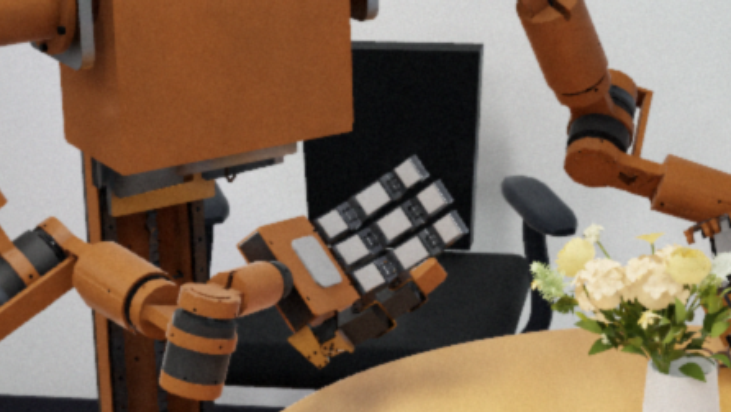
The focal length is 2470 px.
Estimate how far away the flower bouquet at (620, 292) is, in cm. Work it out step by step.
Actual size ≈ 20.3 cm
Edges: (532, 271), (729, 318)
Size in pixels = √((729 - 532)² + (318 - 271)²) = 203 px
Depth = focal length · actual size / size in pixels = 2470 · 20.3 / 203 = 247.0 cm
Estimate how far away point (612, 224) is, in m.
4.289
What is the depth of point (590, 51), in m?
3.043
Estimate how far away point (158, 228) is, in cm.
310.7
